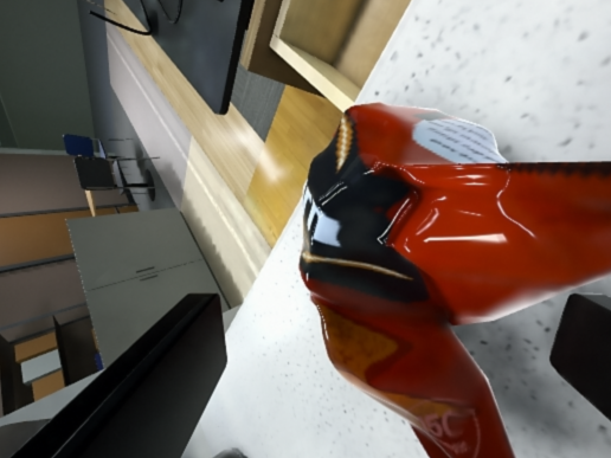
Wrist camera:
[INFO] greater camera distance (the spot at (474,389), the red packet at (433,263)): The spot at (474,389)
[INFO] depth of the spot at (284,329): 0.219 m
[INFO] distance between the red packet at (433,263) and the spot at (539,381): 0.097 m
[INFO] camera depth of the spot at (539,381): 0.085 m
